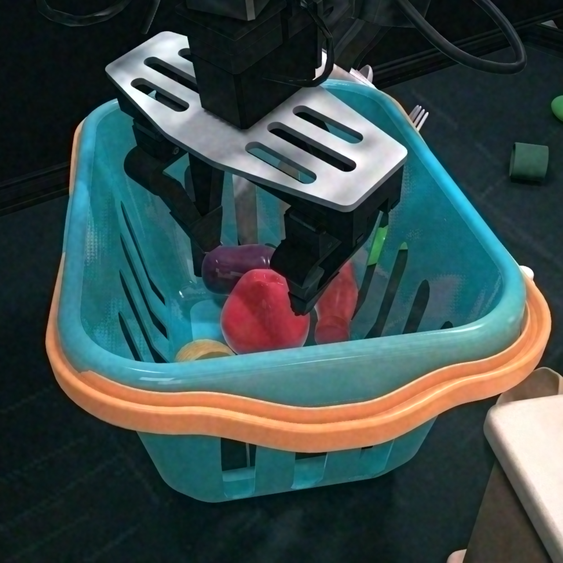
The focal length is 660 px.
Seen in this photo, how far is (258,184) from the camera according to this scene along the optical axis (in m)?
0.286

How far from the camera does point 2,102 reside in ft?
1.663

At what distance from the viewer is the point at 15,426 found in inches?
14.23

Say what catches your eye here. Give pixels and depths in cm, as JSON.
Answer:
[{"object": "teal basket", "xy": [200, 398], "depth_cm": 21.4}]

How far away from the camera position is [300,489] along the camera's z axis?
1.086ft

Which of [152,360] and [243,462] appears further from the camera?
[152,360]

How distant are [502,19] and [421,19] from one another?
0.209 feet

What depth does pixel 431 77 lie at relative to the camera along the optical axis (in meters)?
0.755

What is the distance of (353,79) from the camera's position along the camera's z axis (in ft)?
1.420

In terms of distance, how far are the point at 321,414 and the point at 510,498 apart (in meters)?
0.079

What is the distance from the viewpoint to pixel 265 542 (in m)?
0.309

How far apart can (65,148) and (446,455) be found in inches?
15.79

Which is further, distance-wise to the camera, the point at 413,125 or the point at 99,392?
the point at 413,125

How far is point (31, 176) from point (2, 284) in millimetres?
119

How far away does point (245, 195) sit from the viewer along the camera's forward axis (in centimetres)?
46.1

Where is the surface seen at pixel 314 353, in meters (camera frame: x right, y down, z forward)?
(0.011, 0.024, 0.221)

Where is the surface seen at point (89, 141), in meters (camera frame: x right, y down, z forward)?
(-0.099, -0.072, 0.341)

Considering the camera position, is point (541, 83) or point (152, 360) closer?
point (152, 360)
